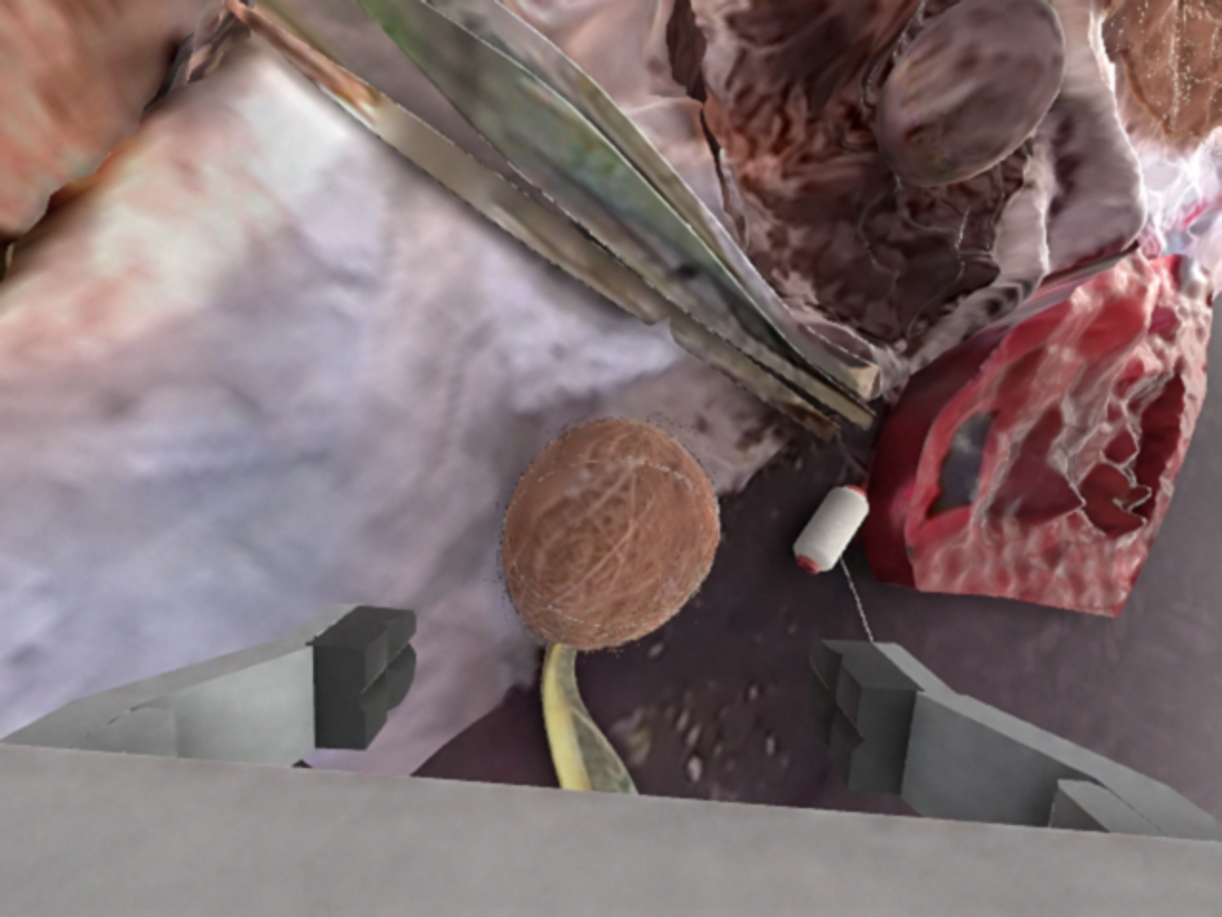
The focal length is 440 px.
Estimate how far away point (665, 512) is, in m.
0.131
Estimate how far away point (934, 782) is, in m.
0.065
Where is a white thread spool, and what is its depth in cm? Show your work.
Location: (820, 532)
Endpoints: (804, 569), (858, 487)
Size in pixels = √((858 - 804)² + (569 - 487)²) = 98 px
Physical size ≈ 5.6 cm
Depth = focal length · physical size / size in pixels = 440 · 5.6 / 98 = 25.1 cm
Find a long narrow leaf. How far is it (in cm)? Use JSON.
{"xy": [575, 260], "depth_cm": 19.4}
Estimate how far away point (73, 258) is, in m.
0.135
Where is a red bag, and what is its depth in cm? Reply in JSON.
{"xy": [1028, 451], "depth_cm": 27.9}
